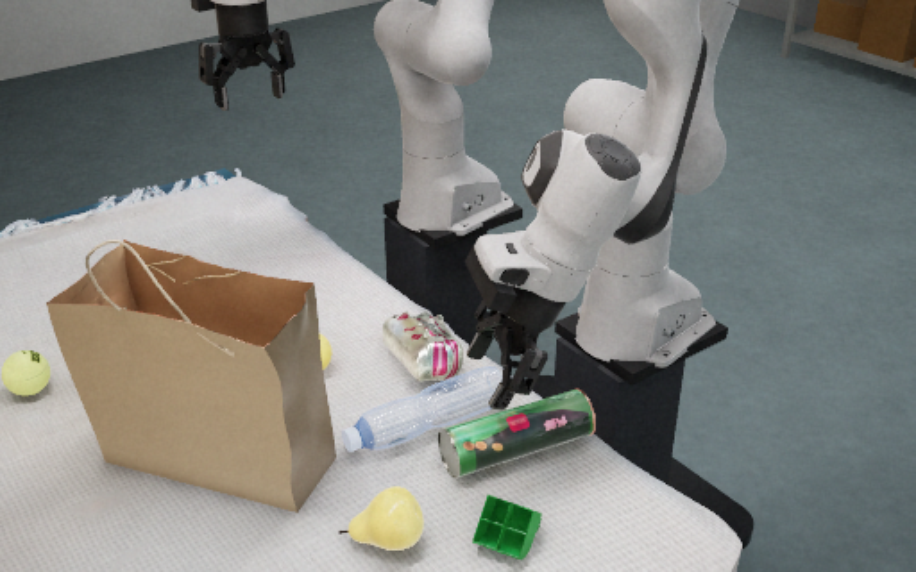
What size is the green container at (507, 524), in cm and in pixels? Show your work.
True size ≈ 6.9 cm
Endpoints: (479, 518), (534, 537)
Apparent size = √((534 − 479)² + (537 − 518)²) = 58 px
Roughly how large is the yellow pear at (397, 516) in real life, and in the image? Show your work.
True size ≈ 7.3 cm
Endpoints: (370, 543), (416, 499)
Apparent size = √((416 − 370)² + (543 − 499)²) = 64 px
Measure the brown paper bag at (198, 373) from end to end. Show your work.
True size ≈ 32.7 cm
Endpoints: (57, 341), (329, 403)
Apparent size = √((329 − 57)² + (403 − 341)²) = 279 px
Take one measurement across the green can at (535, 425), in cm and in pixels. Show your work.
True size ≈ 20.9 cm
Endpoints: (440, 456), (592, 407)
Apparent size = √((592 − 440)² + (456 − 407)²) = 160 px
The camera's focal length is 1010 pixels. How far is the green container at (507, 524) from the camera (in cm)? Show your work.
Depth = focal length × true size ÷ apparent size = 1010 × 6.9 ÷ 58 = 120.2 cm
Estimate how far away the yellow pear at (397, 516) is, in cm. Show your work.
Depth = focal length × true size ÷ apparent size = 1010 × 7.3 ÷ 64 = 115.2 cm
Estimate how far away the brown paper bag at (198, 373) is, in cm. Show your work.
Depth = focal length × true size ÷ apparent size = 1010 × 32.7 ÷ 279 = 118.4 cm
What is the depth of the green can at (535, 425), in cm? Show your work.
Depth = focal length × true size ÷ apparent size = 1010 × 20.9 ÷ 160 = 131.9 cm
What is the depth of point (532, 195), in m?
1.151
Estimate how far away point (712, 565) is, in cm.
116.7
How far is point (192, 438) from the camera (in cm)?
122.7
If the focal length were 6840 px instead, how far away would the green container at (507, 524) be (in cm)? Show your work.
Depth = focal length × true size ÷ apparent size = 6840 × 6.9 ÷ 58 = 813.7 cm
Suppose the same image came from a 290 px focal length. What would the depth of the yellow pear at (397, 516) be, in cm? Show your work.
Depth = focal length × true size ÷ apparent size = 290 × 7.3 ÷ 64 = 33.1 cm
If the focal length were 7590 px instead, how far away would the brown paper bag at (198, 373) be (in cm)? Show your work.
Depth = focal length × true size ÷ apparent size = 7590 × 32.7 ÷ 279 = 889.6 cm
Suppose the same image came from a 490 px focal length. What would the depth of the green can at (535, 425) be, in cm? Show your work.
Depth = focal length × true size ÷ apparent size = 490 × 20.9 ÷ 160 = 64.0 cm
